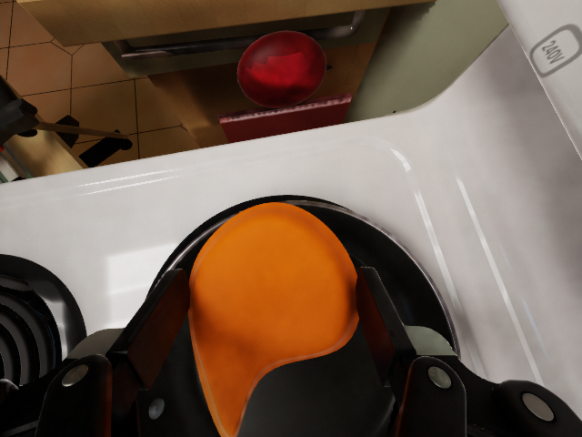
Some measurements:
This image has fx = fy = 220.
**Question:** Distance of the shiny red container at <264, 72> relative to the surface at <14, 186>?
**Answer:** 12.8 inches

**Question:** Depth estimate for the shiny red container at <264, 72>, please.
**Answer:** 13.5 inches

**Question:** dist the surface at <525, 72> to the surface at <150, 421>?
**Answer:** 13.0 inches

